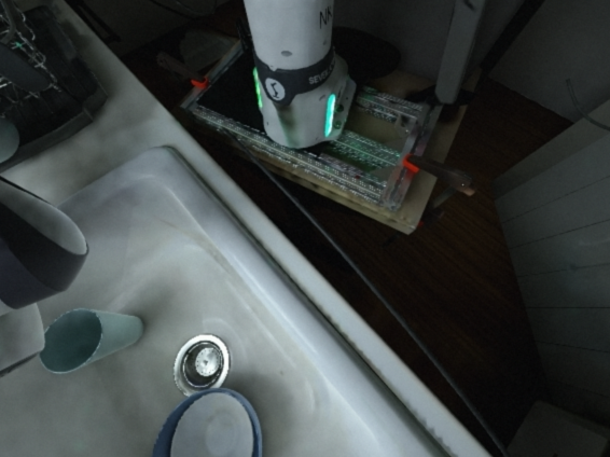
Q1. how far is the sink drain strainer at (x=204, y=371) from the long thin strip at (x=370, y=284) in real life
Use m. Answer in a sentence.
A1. distance from the long thin strip at (x=370, y=284) to the sink drain strainer at (x=204, y=371) is roughly 0.442 meters

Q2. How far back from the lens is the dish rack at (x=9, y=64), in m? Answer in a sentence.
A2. The dish rack at (x=9, y=64) sits 0.314 meters from the camera.

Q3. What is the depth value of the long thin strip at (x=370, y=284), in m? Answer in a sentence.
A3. The long thin strip at (x=370, y=284) has a depth from the camera of 0.223 meters.

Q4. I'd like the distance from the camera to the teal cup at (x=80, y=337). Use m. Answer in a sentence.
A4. The range from the camera to the teal cup at (x=80, y=337) is 0.395 meters.

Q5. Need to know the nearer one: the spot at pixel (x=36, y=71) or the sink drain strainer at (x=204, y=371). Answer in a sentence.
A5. Between the spot at pixel (x=36, y=71) and the sink drain strainer at (x=204, y=371), the one that comes first in depth is the spot at pixel (x=36, y=71).

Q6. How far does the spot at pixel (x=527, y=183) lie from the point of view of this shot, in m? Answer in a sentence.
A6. The spot at pixel (x=527, y=183) is at a depth of 1.100 meters.

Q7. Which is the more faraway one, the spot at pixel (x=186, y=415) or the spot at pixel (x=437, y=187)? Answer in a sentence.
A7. Between the spot at pixel (x=186, y=415) and the spot at pixel (x=437, y=187), the object deeper in the scene is the spot at pixel (x=437, y=187).

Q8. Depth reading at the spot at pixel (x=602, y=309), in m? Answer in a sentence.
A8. The spot at pixel (x=602, y=309) appears at a camera distance of 0.812 meters.

